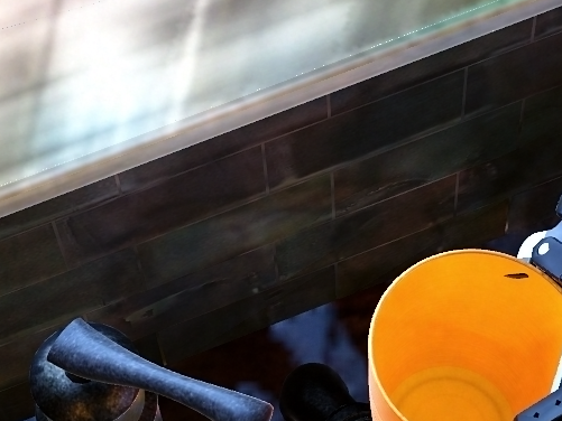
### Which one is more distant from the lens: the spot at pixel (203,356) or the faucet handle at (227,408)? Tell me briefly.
It's the spot at pixel (203,356).

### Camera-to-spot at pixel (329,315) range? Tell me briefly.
97.6cm or so.

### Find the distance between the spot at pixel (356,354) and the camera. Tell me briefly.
The spot at pixel (356,354) sits about 96.4cm away.

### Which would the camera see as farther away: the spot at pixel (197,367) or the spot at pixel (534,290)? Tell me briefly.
The spot at pixel (197,367), I'd say.

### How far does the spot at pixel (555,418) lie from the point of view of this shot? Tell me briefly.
It's about 59.0cm away.

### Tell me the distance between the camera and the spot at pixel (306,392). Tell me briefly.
Around 82.4cm.

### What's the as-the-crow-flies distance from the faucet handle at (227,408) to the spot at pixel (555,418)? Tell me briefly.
About 11.7cm.

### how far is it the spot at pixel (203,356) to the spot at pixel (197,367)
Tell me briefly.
Just about 0.7cm.

